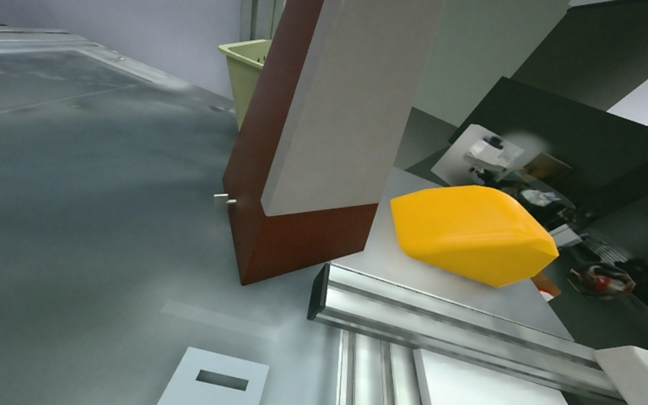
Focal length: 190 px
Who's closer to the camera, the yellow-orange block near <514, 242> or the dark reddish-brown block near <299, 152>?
dark reddish-brown block
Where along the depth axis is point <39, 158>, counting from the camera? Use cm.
15.1
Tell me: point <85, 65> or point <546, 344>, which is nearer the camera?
point <546, 344>
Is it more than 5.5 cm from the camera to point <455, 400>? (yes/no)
Yes
